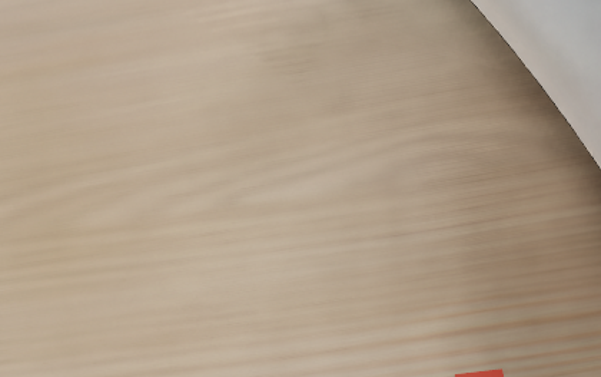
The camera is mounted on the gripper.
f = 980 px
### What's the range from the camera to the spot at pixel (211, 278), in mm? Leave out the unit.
298

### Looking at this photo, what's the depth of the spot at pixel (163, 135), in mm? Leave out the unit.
299

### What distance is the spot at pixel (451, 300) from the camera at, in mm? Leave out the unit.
298

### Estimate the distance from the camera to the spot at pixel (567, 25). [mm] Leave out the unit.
262

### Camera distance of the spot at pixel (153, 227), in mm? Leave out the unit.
298

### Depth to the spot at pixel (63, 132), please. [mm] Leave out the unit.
299

